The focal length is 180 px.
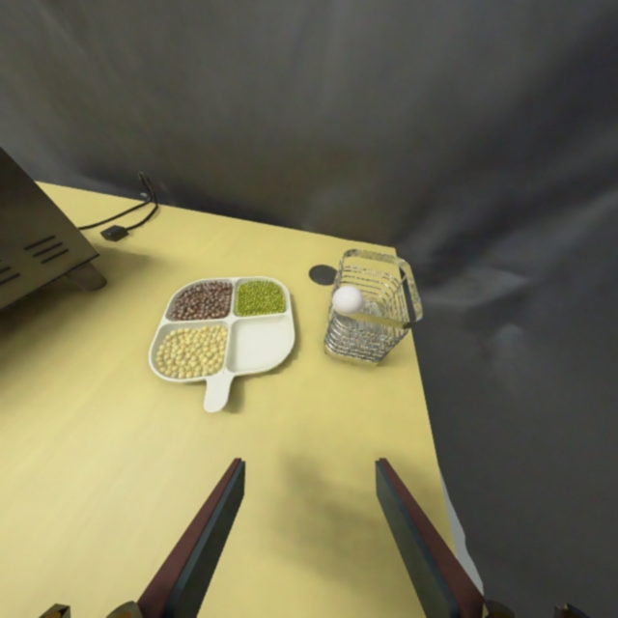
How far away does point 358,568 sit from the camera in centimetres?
13.4

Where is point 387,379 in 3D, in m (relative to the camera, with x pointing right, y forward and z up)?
(0.099, 0.228, -0.088)

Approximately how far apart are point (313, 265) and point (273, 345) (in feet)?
0.629

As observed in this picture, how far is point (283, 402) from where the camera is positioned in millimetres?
200

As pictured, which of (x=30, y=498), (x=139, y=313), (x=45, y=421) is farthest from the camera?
(x=139, y=313)

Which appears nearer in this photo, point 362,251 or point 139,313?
point 362,251

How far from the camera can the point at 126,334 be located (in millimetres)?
233

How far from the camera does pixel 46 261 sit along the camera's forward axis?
0.715 feet

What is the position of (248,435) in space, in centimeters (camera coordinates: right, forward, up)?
(-6.0, 17.8, -12.5)

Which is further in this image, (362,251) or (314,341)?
(314,341)

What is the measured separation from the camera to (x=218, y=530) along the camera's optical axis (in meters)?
0.077

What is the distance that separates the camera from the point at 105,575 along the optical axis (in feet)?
0.401

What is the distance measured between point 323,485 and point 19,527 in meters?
0.225

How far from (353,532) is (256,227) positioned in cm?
50.3

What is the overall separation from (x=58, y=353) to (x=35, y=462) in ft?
0.371

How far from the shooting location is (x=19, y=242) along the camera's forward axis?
19.6cm

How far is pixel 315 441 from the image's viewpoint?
18.0 cm
